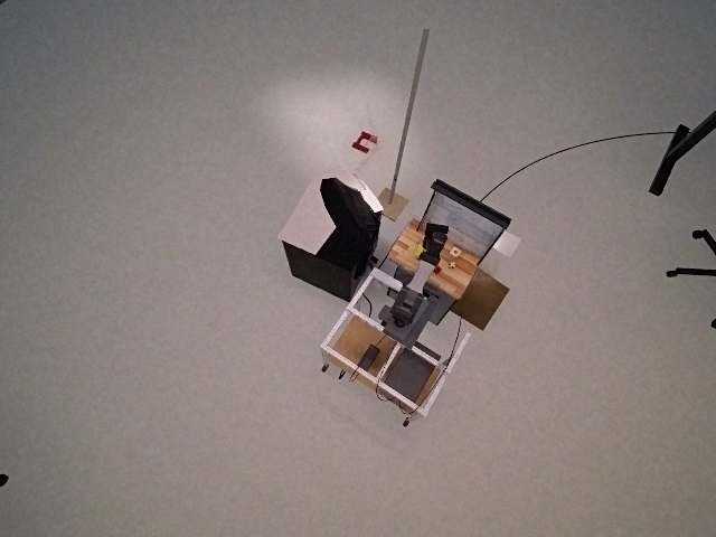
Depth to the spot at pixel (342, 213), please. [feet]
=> ~7.3 feet
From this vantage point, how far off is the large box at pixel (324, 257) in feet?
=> ~7.1 feet
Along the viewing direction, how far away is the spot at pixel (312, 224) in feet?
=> ~7.3 feet
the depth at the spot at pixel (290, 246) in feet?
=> ~7.3 feet
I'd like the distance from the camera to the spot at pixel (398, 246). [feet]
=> ~7.0 feet
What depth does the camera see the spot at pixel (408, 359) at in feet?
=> ~6.6 feet
